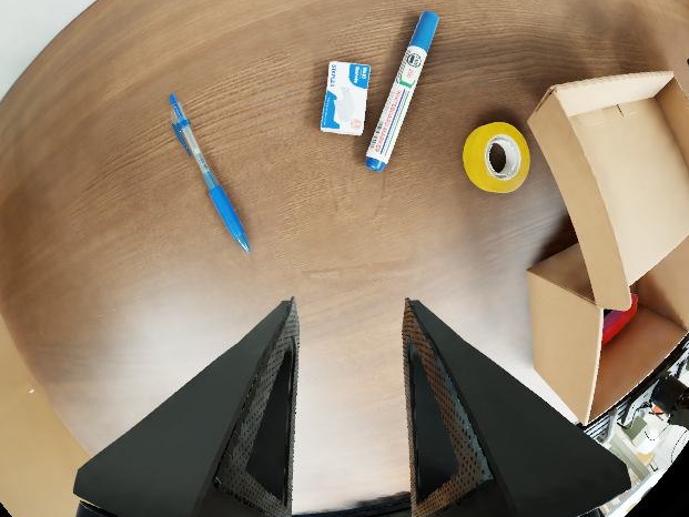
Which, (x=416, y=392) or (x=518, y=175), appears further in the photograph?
(x=518, y=175)

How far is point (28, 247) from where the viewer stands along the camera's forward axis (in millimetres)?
222

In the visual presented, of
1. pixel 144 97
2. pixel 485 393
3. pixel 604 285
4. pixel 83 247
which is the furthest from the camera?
pixel 83 247

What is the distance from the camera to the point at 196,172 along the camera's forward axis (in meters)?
0.212

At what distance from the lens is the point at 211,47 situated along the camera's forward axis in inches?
7.20

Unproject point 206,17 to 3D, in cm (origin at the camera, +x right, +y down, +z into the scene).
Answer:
(-11.8, -20.2, 17.4)

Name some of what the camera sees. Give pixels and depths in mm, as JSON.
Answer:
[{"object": "blue pen", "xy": [220, 198], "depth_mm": 208}, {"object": "brown cardboard container", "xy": [598, 134], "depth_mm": 151}, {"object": "yellow tape roll", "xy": [514, 149], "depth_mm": 199}]

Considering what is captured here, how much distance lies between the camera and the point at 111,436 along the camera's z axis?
1.000 feet

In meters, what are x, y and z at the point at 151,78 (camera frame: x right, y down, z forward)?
(-0.169, -0.154, 0.186)

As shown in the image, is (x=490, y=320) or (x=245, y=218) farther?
(x=490, y=320)

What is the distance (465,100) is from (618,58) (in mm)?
243

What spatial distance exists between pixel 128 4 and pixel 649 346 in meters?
0.654

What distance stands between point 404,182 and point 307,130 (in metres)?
0.083

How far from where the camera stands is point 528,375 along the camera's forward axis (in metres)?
0.279

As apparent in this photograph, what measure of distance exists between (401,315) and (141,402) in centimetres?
32.6

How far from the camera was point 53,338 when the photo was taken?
0.257m

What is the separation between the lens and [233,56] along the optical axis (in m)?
0.187

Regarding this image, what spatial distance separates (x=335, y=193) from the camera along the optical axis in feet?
0.723
